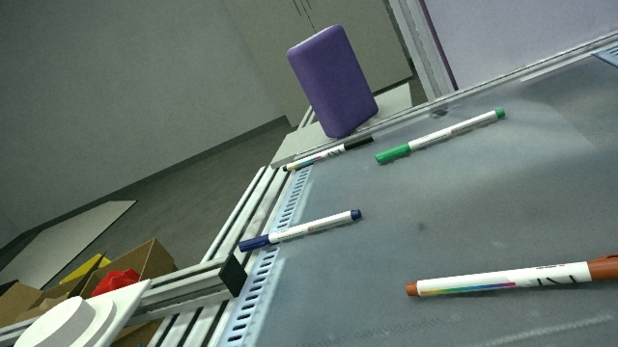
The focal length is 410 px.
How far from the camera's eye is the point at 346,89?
57.7cm

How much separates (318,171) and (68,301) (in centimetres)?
31.3

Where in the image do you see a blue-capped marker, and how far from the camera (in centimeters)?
[278, 234], 41.5 centimeters

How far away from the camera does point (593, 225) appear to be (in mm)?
249

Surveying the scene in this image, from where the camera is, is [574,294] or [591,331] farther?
[574,294]

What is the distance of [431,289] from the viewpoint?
10.02 inches

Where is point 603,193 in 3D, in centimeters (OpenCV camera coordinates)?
(19.2, 1.3, 26.7)

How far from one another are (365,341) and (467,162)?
0.674ft

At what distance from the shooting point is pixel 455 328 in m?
0.232

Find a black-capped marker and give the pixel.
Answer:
[329,151]

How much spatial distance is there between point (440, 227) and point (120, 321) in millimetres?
294

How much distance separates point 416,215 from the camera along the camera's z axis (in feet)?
1.137

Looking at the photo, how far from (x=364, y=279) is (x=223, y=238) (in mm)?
264

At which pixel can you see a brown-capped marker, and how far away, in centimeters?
[571, 275], 21.5 centimeters

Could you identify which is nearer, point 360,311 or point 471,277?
point 471,277

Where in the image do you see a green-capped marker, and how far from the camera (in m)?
[462,128], 0.433 m

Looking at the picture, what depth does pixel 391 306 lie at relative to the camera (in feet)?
0.883

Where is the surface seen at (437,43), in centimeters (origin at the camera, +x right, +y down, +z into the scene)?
(16.5, -16.6, 52.5)

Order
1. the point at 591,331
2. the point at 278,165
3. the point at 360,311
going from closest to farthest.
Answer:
1. the point at 591,331
2. the point at 360,311
3. the point at 278,165

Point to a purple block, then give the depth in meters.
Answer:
[337, 70], 0.567 meters

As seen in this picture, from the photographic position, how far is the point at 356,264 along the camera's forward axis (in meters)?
0.327

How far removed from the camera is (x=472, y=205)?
32.1 centimetres
